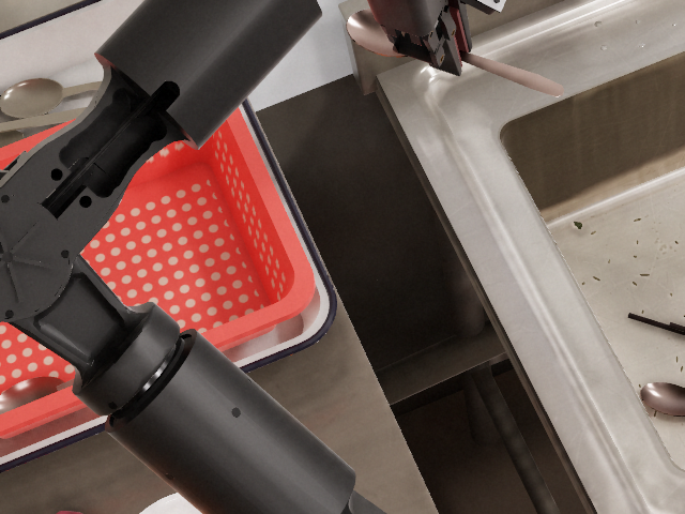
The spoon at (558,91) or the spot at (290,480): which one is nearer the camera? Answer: the spot at (290,480)
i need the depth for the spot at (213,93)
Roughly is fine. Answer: approx. 3 feet
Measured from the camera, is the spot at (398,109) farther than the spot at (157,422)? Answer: yep
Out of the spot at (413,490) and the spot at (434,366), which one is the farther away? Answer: the spot at (434,366)
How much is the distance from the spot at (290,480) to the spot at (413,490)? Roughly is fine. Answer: approx. 1 foot
